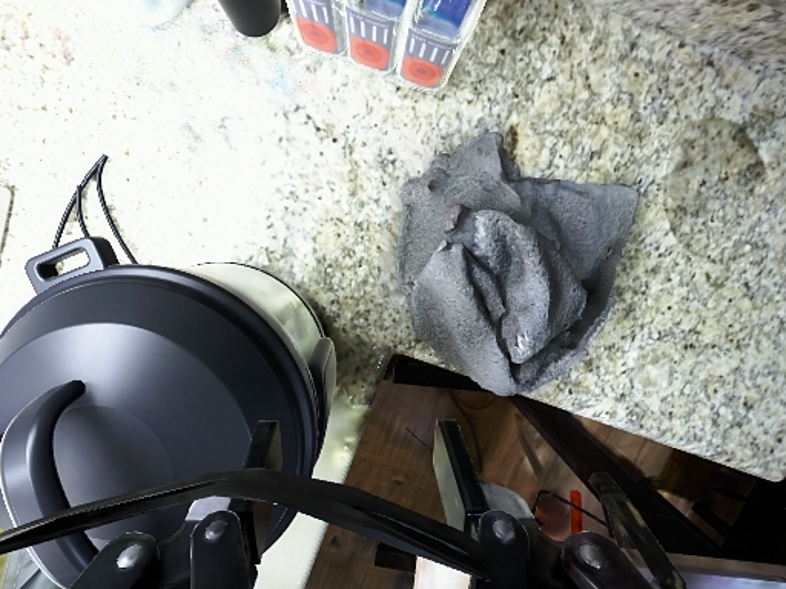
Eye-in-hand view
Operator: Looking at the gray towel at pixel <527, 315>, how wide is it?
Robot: 270 millimetres
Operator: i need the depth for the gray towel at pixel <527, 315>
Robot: 370 millimetres
